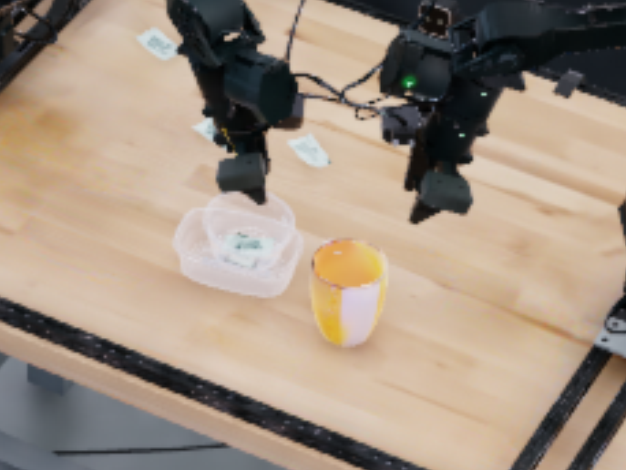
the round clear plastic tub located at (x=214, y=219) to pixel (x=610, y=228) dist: 0.49 metres
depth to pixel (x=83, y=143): 3.85 metres
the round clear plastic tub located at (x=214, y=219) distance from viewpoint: 3.66 metres
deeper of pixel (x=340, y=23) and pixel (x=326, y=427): pixel (x=340, y=23)
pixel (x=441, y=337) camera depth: 3.62 metres
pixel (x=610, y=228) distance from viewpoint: 3.77 metres
